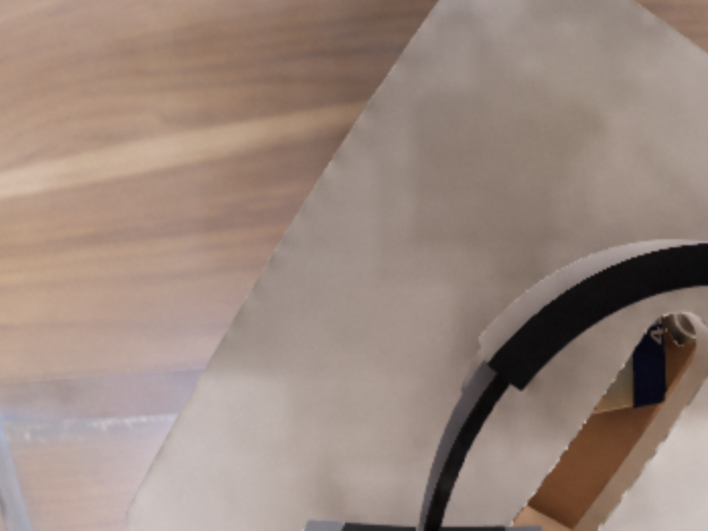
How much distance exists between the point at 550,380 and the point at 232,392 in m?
0.06

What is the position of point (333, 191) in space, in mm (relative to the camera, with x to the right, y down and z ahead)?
(-4, -13, 116)

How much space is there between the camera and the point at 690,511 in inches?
4.43

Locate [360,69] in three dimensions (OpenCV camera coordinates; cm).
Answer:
(0.1, -7.0, 22.4)

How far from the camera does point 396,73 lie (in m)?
0.11

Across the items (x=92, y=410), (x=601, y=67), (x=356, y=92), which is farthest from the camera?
(x=92, y=410)

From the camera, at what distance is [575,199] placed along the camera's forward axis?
111 mm

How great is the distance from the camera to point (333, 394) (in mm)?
119

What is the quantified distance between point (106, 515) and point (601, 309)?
252mm

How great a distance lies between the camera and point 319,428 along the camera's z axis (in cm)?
12.0

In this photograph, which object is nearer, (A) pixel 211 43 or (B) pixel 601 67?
(B) pixel 601 67

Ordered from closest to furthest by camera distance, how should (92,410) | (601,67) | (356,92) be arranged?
(601,67)
(356,92)
(92,410)

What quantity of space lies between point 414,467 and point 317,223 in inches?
1.93

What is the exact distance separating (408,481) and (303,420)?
2.3 cm

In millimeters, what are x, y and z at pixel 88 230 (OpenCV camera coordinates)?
(-105, -13, 241)

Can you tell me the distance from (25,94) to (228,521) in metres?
0.20

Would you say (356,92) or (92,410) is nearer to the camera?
(356,92)

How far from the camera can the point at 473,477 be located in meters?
0.12

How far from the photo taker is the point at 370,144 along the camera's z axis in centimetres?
11.5

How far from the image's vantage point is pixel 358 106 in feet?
0.74

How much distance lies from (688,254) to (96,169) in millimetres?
227

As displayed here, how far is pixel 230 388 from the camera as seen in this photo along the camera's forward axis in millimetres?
121

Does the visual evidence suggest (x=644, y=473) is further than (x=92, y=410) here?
No
